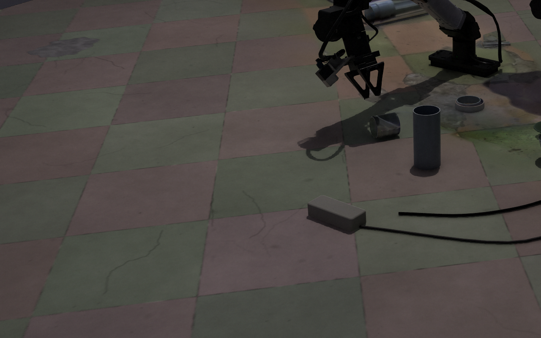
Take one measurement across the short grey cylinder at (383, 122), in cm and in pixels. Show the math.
Actual size ≈ 5.3 cm
Edges: (382, 114), (387, 136)
Size in pixels = √((387 − 382)² + (136 − 114)²) = 23 px
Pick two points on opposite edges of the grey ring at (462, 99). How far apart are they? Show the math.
Actual size ≈ 6.0 cm
Edges: (456, 100), (480, 100)
Size in pixels = 480 − 456 = 24 px
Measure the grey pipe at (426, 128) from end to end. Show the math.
Actual size ≈ 14.4 cm
Edges: (426, 105), (427, 170)
Size in pixels = √((427 − 426)² + (170 − 105)²) = 65 px
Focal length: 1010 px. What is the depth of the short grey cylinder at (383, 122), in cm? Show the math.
Depth = focal length × actual size ÷ size in pixels = 1010 × 5.3 ÷ 23 = 232.7 cm
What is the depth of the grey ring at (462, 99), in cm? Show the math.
Depth = focal length × actual size ÷ size in pixels = 1010 × 6.0 ÷ 24 = 252.5 cm
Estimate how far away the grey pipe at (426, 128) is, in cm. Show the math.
Depth = focal length × actual size ÷ size in pixels = 1010 × 14.4 ÷ 65 = 223.8 cm
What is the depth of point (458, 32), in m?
2.698
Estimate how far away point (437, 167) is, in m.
2.249
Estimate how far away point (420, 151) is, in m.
2.231
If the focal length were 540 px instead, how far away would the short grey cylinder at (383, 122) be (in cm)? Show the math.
Depth = focal length × actual size ÷ size in pixels = 540 × 5.3 ÷ 23 = 124.4 cm
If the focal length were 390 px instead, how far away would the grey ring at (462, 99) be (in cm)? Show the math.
Depth = focal length × actual size ÷ size in pixels = 390 × 6.0 ÷ 24 = 97.5 cm
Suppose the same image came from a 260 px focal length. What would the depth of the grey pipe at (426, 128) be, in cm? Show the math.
Depth = focal length × actual size ÷ size in pixels = 260 × 14.4 ÷ 65 = 57.6 cm
